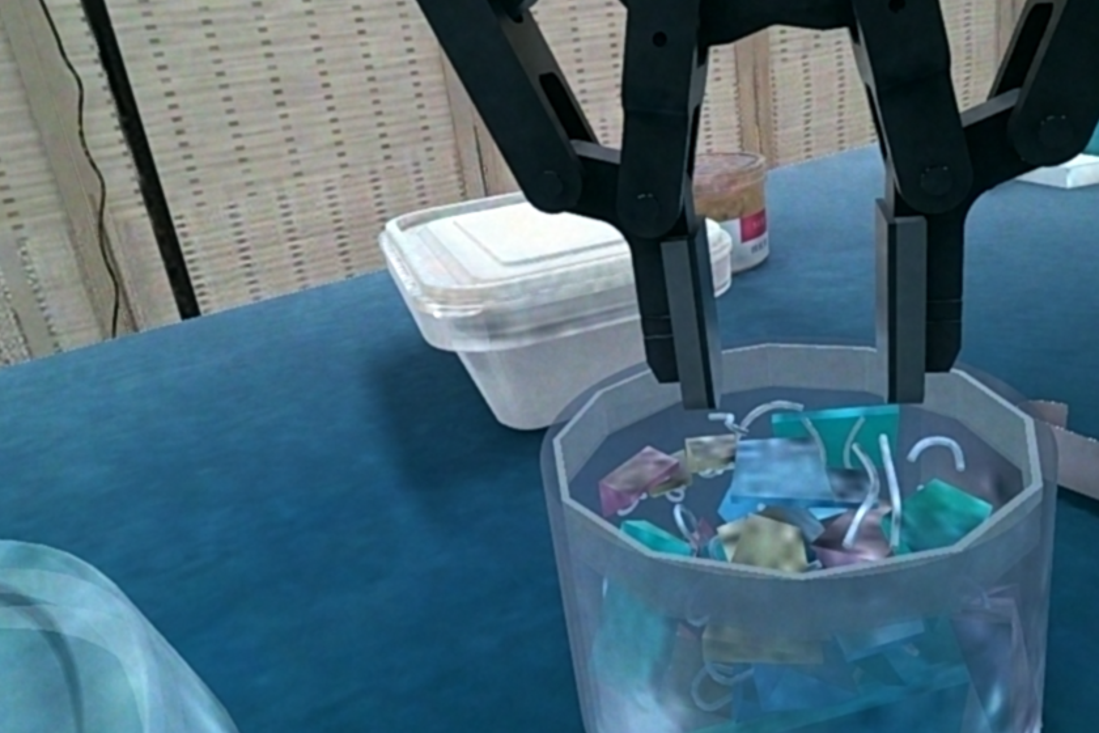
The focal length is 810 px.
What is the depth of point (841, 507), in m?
0.180
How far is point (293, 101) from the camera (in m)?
1.011
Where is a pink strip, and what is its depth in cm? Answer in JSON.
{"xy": [1082, 466], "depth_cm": 23.4}
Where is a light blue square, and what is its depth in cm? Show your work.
Pixel: (756, 471)
Edge pixels: (732, 474), (825, 471)
Apparent span = √((825 - 732)² + (474 - 471)²) = 93 px
Actual span ≈ 1.9 cm
Distance = focal length × actual span / apparent span = 810 × 1.9 / 93 = 16.5 cm
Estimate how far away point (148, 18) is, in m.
0.912
